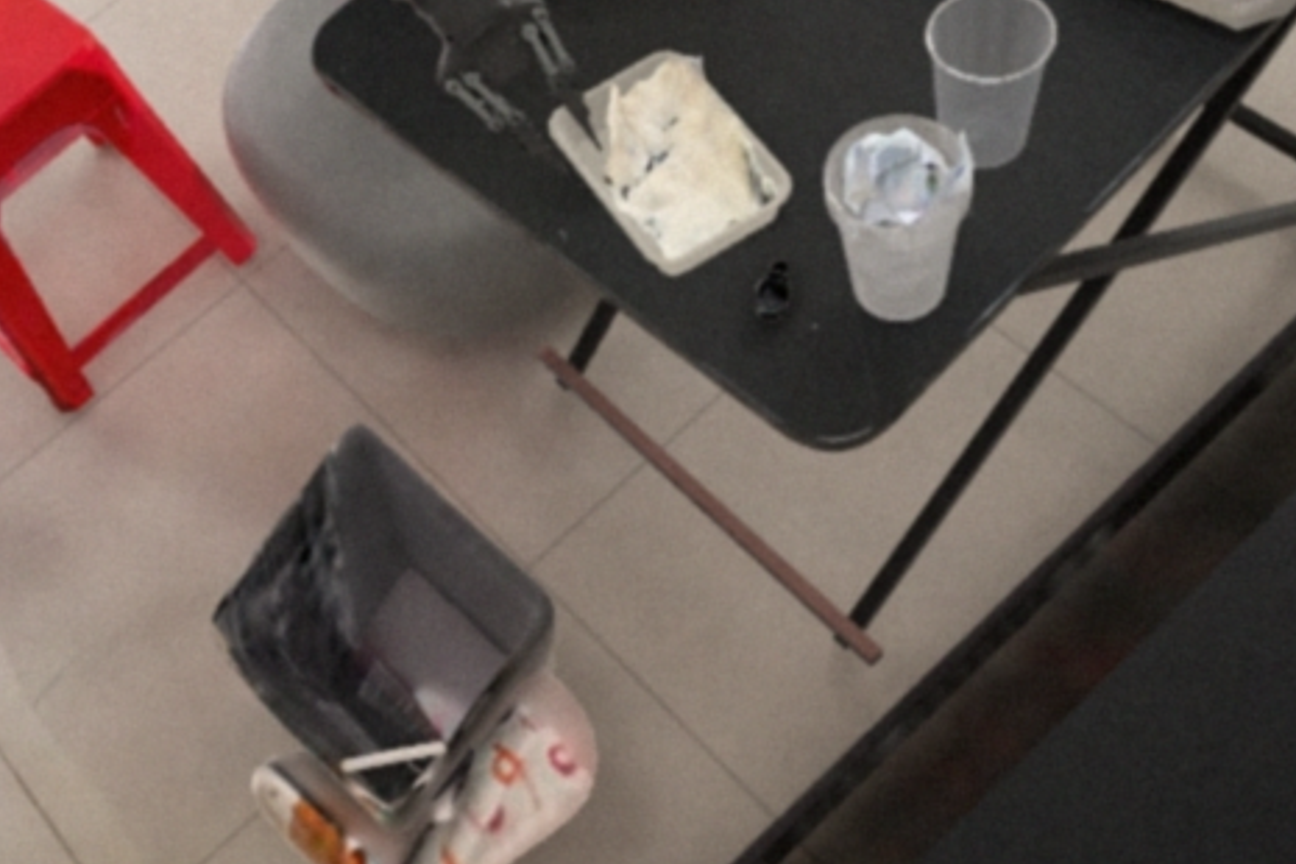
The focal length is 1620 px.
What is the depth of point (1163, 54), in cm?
118.4
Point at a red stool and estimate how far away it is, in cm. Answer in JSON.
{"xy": [12, 96], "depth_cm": 184.7}
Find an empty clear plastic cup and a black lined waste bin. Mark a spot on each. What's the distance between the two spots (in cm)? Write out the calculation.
Empty clear plastic cup: pixel (968, 51), depth ≈ 115.5 cm
Black lined waste bin: pixel (436, 634), depth ≈ 181.4 cm
Offset in the image plane ≈ 66.8 cm
Depth offset = 181.4 - 115.5 = 65.9 cm
Straight-line distance = sqrt(offset in the image plane^2 + depth offset^2) = sqrt(66.8^2 + 65.9^2) = 93.8 cm
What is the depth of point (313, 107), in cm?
199.1
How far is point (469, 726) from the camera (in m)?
1.552
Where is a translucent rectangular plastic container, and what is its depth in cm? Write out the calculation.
Location: (673, 171)
Opposite edges: (607, 207), (733, 114)
Apparent size = sqrt((733 - 607)^2 + (207 - 114)^2) = 157 px
Physical size ≈ 12.0 cm
Distance = focal length * physical size / apparent size = 1620 * 12.0 / 157 = 123.8 cm
